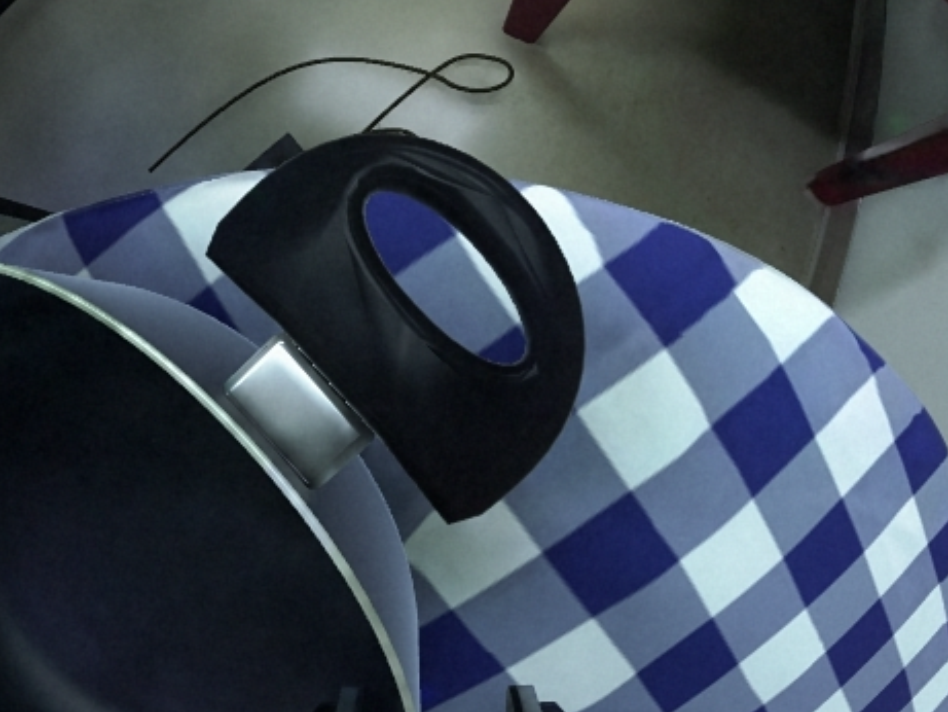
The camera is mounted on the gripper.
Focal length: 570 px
1. Relative to my fingertips, how far to the side is the black pot at (x=171, y=521)?
4.2 in left
2. Relative to my fingertips, how far to the side is the spot at pixel (x=190, y=704)?
4.4 in left
3. Relative to my fingertips, how far to the side is the spot at pixel (x=636, y=293)?
3.1 in right
4. Relative to my fingertips, how far to the side is the spot at pixel (x=393, y=221)?
0.6 in left
5. How far in front of the tool tip does the black pot at (x=171, y=521) sit along the gripper's pointing direction, ignoring sideways offset?
2.9 in
